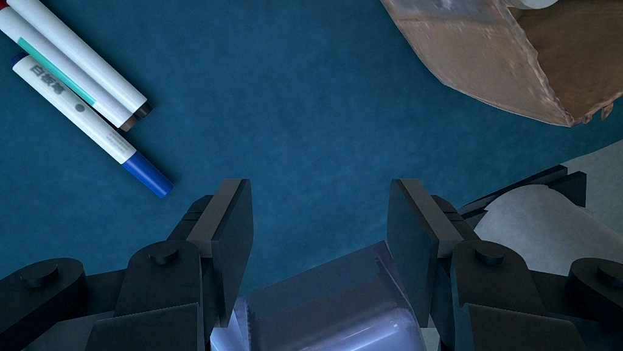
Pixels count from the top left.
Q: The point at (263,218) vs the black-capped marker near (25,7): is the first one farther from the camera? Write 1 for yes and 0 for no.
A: 1
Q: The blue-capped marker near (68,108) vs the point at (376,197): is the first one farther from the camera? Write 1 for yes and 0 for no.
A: 0
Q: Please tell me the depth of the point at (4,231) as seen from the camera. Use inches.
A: Looks like 13 in.
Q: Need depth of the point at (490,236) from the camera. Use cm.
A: Depth: 40 cm.
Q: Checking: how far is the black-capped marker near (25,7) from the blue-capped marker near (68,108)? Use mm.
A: Somewhere around 70 mm.
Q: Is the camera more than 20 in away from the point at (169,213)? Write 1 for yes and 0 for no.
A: 0
